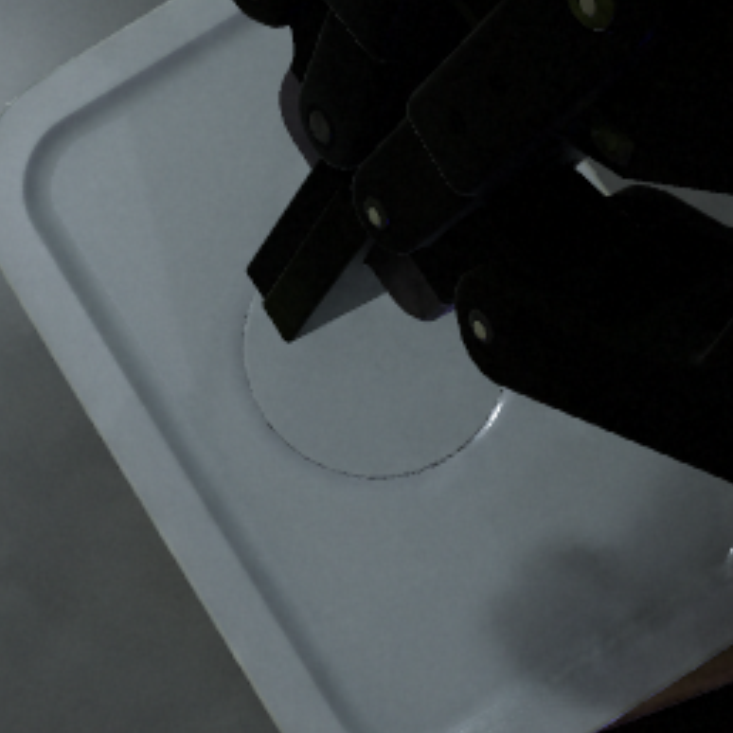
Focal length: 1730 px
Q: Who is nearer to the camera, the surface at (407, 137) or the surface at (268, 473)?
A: surface at (407, 137)
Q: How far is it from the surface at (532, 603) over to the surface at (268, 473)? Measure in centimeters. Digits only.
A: 5.3
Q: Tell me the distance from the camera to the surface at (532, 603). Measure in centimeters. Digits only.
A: 31.7
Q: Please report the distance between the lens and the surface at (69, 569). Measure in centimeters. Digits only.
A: 47.7
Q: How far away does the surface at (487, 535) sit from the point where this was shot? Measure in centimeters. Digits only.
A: 31.9
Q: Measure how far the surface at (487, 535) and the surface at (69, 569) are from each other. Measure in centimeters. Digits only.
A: 19.2
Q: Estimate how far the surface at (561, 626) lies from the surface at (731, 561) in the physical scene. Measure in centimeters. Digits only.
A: 3.3
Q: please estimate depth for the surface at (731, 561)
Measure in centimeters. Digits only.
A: 31.7
